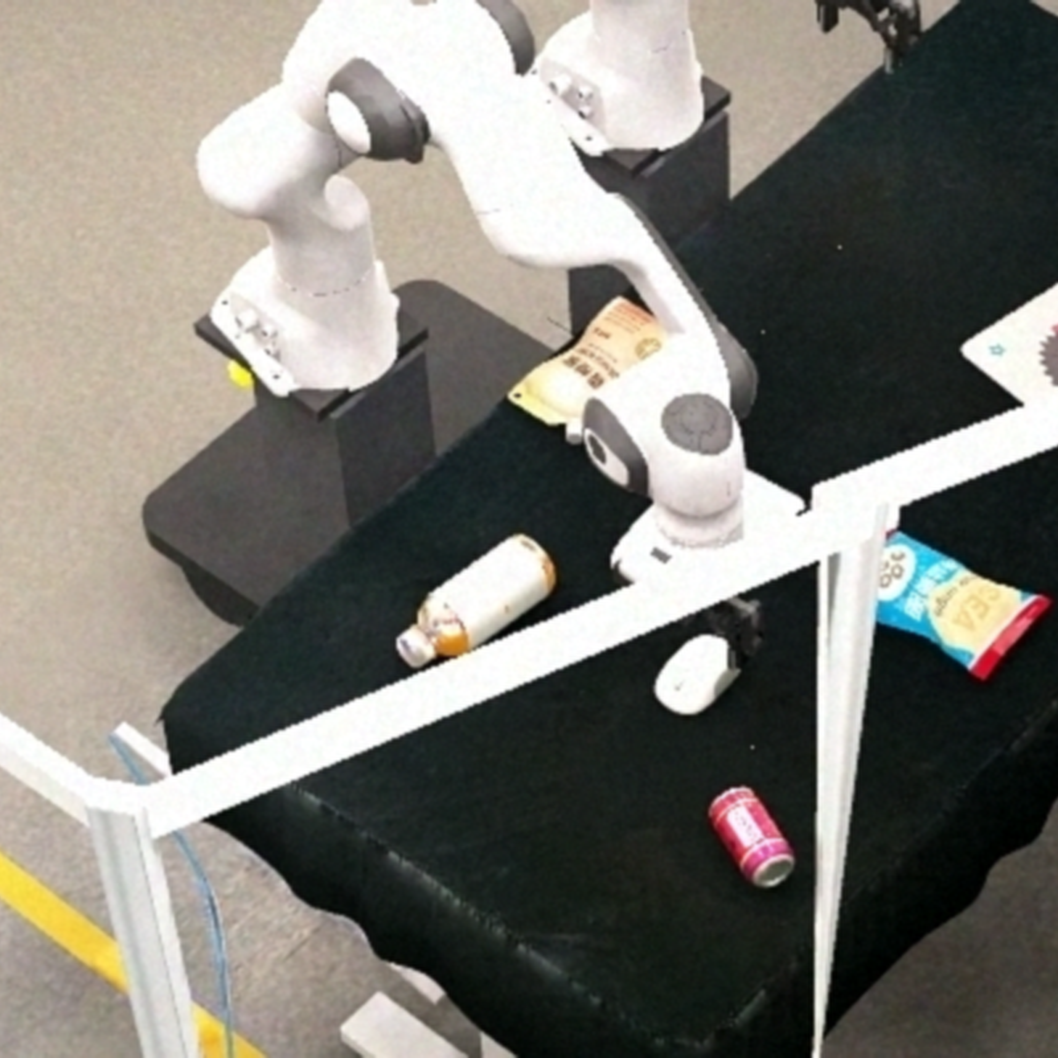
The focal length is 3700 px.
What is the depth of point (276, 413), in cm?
418.1
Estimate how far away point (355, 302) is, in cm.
401.2
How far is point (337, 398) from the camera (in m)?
4.073
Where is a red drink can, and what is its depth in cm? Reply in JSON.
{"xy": [744, 821], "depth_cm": 360.3}
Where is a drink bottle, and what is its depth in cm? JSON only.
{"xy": [453, 614], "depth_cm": 379.2}
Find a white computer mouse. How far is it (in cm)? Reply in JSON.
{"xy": [702, 678], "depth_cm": 374.8}
